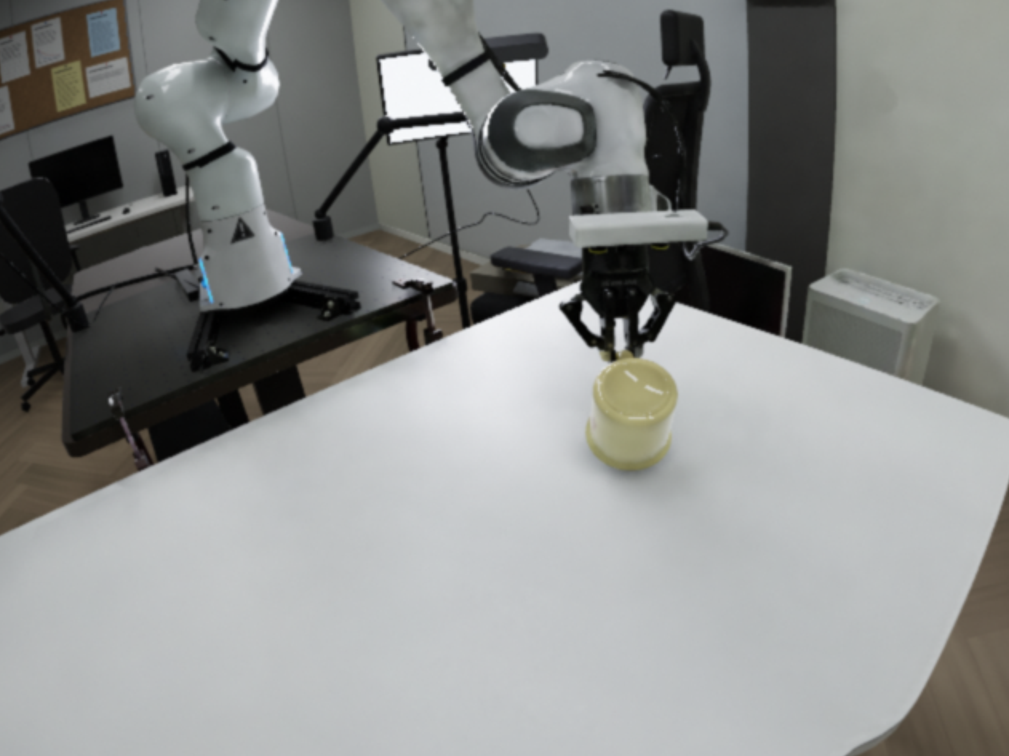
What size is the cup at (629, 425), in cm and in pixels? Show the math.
True size ≈ 12.2 cm
Edges: (622, 469), (642, 358)
Size in pixels = √((642 − 622)² + (469 − 358)²) = 113 px
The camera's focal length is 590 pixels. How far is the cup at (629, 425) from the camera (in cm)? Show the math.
Depth = focal length × true size / size in pixels = 590 × 12.2 / 113 = 63.7 cm
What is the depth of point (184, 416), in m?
1.411
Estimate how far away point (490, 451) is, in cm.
67.0
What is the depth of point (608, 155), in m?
0.597
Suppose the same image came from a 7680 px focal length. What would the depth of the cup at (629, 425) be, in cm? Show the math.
Depth = focal length × true size / size in pixels = 7680 × 12.2 / 113 = 829.2 cm
